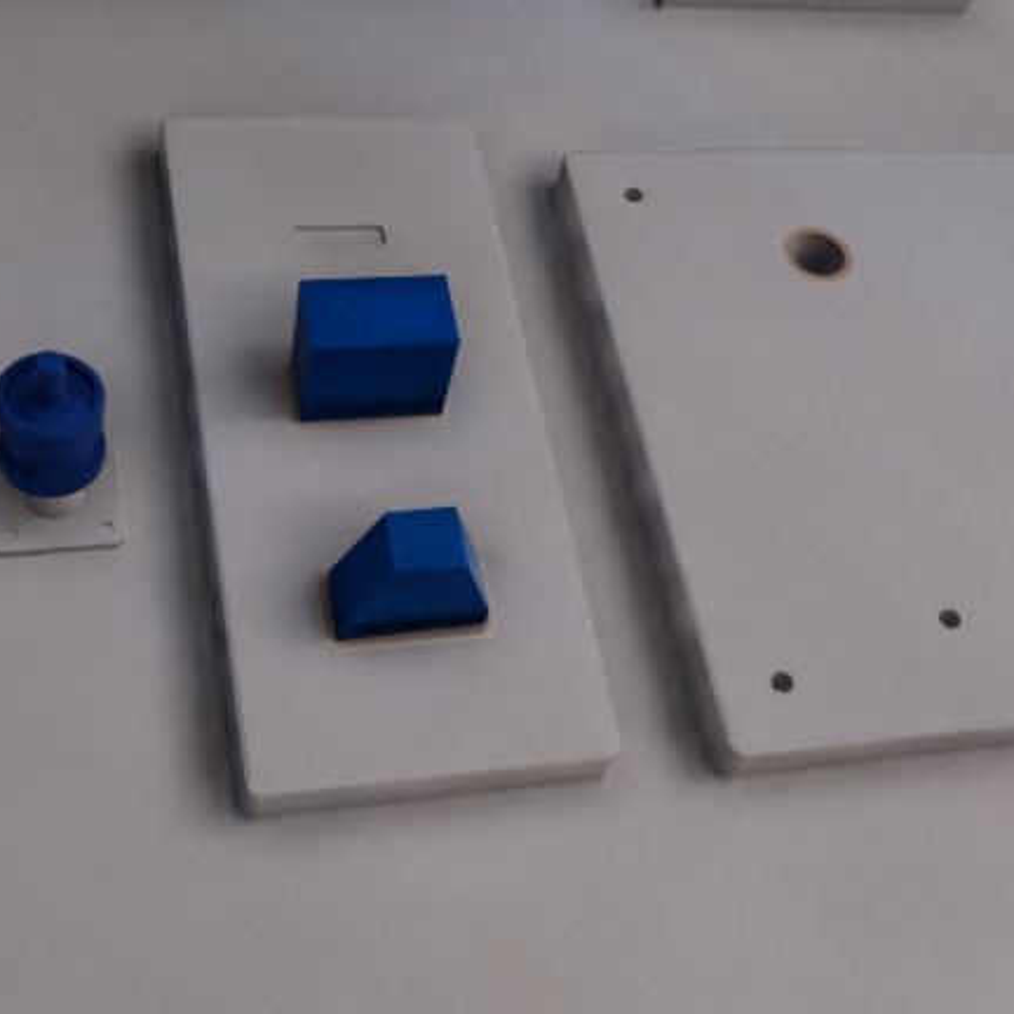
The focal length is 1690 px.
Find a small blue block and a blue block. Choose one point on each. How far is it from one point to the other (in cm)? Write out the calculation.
Small blue block: pixel (430, 545), depth ~ 21.6 cm
Blue block: pixel (341, 372), depth ~ 23.4 cm
Offset in the image plane ~ 2.7 cm
Depth offset = 23.4 - 21.6 = 1.8 cm
Distance = sqrt(offset in the image plane**2 + depth offset**2) = sqrt(2.7**2 + 1.8**2) = 3.2 cm
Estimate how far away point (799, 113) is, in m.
0.31
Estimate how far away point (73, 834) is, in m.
0.21
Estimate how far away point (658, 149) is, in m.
0.30
